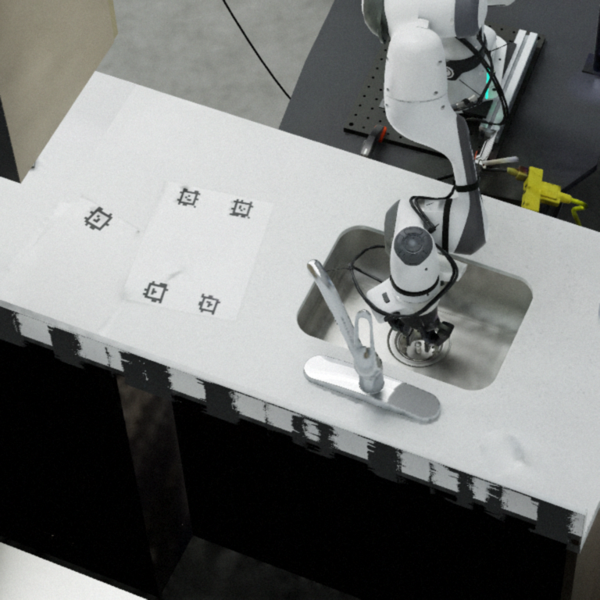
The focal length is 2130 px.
depth at the white paper at (x=222, y=236) ... 3.95 m
distance from camera to the faucet base plate at (x=422, y=399) ... 3.71 m
the faucet spout at (x=331, y=294) ↔ the faucet base plate at (x=422, y=399) distance ... 0.24 m
the faucet spout at (x=331, y=294) depth from viewpoint ... 3.70 m
the faucet handle at (x=362, y=366) depth estimate ... 3.65 m
distance camera to the spot at pixel (x=487, y=467) ... 3.64 m
depth to the spot at pixel (x=80, y=408) ... 3.96 m
the spot at pixel (x=187, y=205) z distance from camera ... 3.99 m
